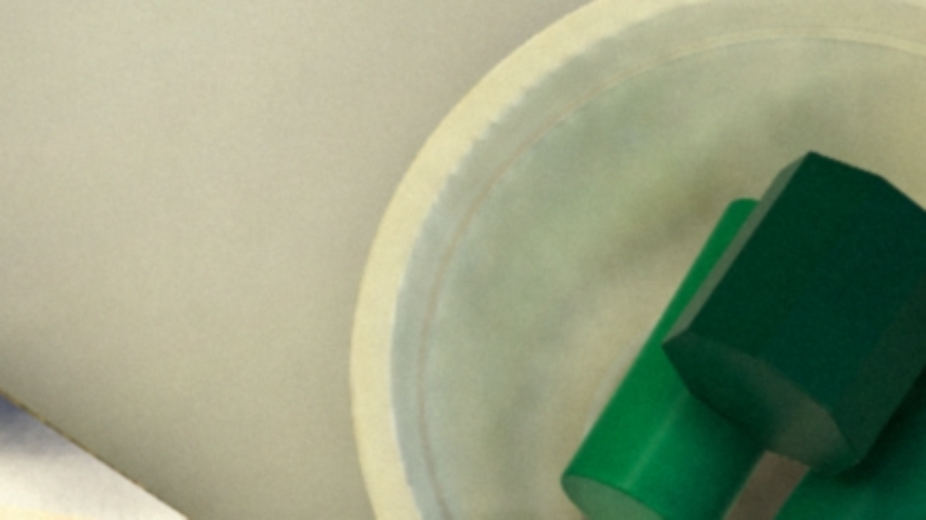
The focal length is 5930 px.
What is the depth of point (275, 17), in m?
1.107
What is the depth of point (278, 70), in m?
1.103
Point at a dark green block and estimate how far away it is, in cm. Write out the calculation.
Pixel: (812, 256)
Edges: (727, 247), (916, 378)
Size in pixels = √((916 − 727)² + (378 − 247)²) = 230 px
Physical size ≈ 4.0 cm
Depth = focal length × physical size / size in pixels = 5930 × 4.0 / 230 = 103.1 cm
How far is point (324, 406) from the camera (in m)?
1.074
